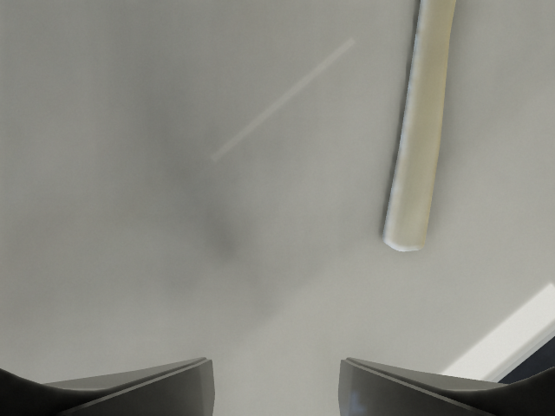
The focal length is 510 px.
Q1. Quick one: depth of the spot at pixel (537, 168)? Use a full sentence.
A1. The spot at pixel (537, 168) has a depth from the camera of 5.6 inches.

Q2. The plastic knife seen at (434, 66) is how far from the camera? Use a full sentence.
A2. The range from the camera to the plastic knife seen at (434, 66) is 5.4 inches.

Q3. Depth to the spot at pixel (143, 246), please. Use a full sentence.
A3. Relative to the camera, the spot at pixel (143, 246) sits at a depth of 5.7 inches.

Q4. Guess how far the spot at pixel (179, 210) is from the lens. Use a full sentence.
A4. The camera sees the spot at pixel (179, 210) at a depth of 5.7 inches.

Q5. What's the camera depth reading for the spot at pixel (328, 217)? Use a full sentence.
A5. The camera is separated from the spot at pixel (328, 217) by 5.7 inches.

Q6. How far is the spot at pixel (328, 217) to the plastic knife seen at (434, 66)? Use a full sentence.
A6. Measured in 3D, the distance from the spot at pixel (328, 217) to the plastic knife seen at (434, 66) is 2.0 inches.

